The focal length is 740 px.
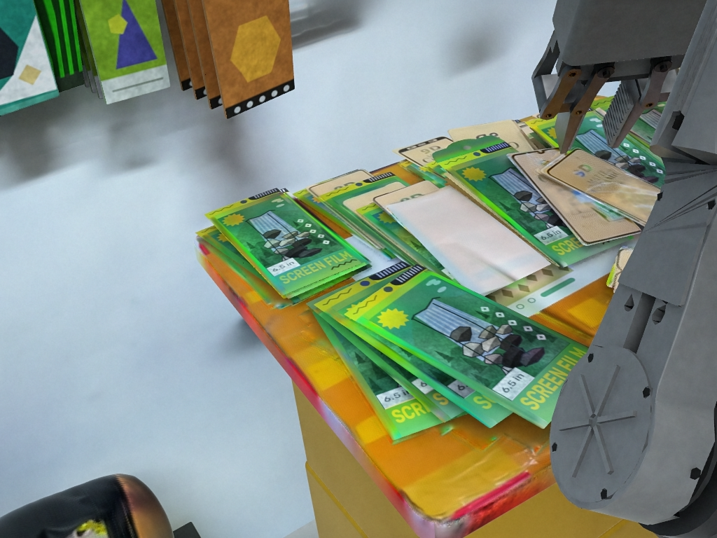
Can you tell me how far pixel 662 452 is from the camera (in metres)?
0.238

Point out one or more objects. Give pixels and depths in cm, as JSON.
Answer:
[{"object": "green package", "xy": [540, 365], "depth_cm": 55.3}, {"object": "beige rectangular packet", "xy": [598, 174], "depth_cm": 77.1}, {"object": "white sheet", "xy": [477, 235], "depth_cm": 71.7}, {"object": "lime green hanging pack", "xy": [136, 42], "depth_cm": 90.6}, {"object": "orange hanging pack", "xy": [255, 31], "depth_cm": 90.5}]

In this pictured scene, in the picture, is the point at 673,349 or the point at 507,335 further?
the point at 507,335

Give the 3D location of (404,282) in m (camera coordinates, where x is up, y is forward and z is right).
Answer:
(-0.012, 0.639, 0.039)

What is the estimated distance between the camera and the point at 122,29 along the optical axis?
0.891m

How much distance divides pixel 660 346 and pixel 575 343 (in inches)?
13.16

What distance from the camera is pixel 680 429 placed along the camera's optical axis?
24.0 cm

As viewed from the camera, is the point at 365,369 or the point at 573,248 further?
the point at 573,248

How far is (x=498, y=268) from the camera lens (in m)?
0.674

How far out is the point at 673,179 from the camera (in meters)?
0.265

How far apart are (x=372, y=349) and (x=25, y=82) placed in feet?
1.815

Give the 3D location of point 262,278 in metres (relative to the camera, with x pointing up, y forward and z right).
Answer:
(-0.009, 0.719, -0.093)

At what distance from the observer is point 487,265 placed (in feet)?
2.227

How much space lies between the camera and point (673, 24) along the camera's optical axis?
41.0cm

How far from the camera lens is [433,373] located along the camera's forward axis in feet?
1.822

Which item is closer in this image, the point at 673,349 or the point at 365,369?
the point at 673,349

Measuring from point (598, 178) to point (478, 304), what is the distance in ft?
0.804
